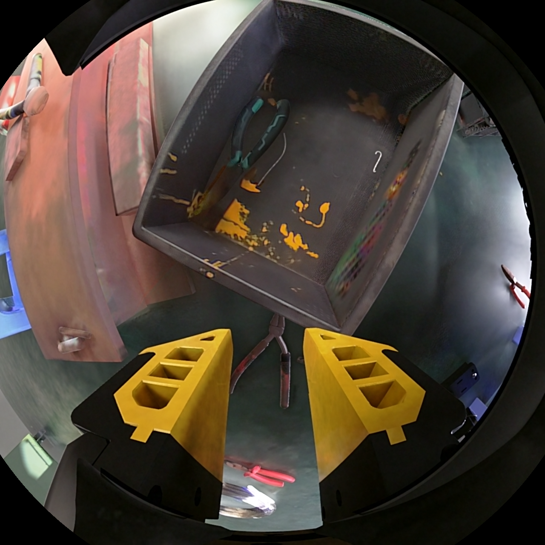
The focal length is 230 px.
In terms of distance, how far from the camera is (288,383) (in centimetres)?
34.6

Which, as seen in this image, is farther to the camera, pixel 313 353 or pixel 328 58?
pixel 328 58

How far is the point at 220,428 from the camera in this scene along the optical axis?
2.62 inches

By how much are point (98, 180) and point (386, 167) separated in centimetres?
42.6

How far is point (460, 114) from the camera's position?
0.205m

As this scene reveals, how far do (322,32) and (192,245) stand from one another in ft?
1.022

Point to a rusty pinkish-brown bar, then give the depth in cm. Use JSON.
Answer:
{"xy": [123, 167], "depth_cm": 25.7}

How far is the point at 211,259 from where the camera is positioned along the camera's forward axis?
212 millimetres

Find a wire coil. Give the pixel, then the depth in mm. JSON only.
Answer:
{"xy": [264, 503], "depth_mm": 463}

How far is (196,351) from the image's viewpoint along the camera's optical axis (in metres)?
0.072

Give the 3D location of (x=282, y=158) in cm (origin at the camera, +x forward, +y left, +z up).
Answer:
(27.2, -1.3, 15.0)

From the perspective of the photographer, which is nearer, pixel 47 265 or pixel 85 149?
pixel 47 265

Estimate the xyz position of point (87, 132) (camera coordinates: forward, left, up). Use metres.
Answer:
(0.222, 0.295, 0.222)

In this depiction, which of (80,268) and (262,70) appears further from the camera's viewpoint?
(262,70)

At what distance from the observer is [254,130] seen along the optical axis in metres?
0.266

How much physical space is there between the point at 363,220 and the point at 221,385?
259mm

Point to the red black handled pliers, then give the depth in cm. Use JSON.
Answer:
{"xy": [273, 330], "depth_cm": 32.6}

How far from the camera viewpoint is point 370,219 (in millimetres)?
242

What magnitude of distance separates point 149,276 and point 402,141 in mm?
426

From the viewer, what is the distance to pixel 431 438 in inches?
1.07
